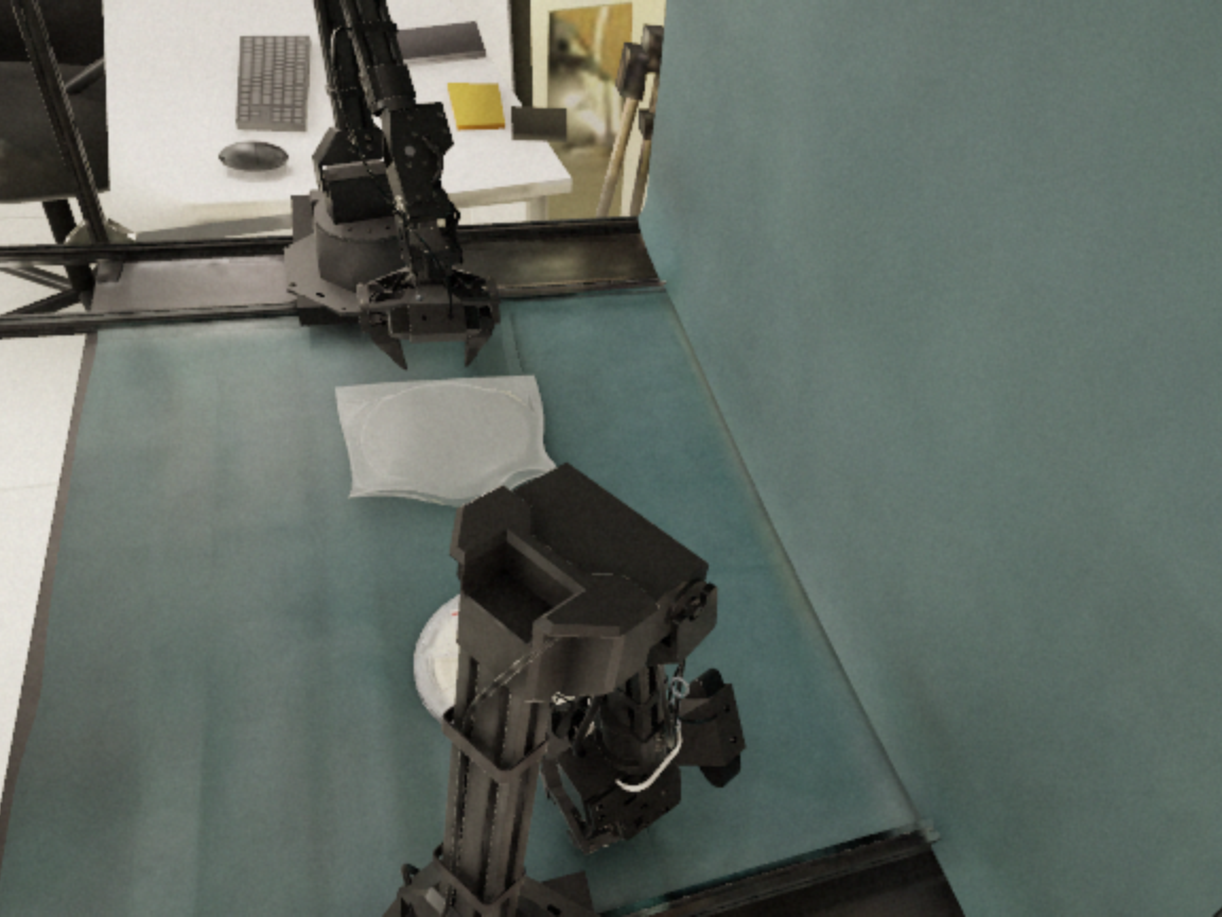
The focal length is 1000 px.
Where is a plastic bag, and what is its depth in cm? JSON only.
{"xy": [459, 461], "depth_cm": 109.9}
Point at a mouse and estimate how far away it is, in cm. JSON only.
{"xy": [247, 158], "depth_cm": 149.5}
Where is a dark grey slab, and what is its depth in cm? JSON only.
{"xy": [463, 41], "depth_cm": 195.5}
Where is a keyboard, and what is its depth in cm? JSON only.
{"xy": [274, 68], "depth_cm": 175.0}
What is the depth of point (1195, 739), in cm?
58.5
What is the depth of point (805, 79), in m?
0.958
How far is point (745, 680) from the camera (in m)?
0.965
